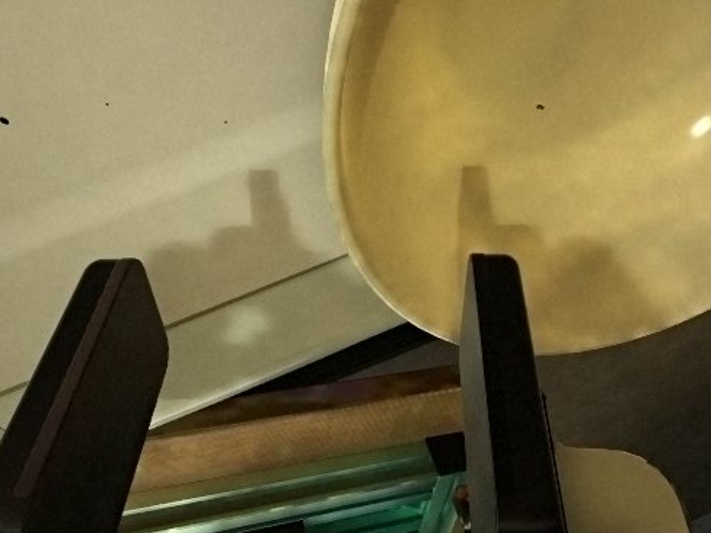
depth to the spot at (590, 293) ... 16.9 cm
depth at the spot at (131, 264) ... 8.7 cm
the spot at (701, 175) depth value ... 17.2 cm
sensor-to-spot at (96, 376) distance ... 7.8 cm
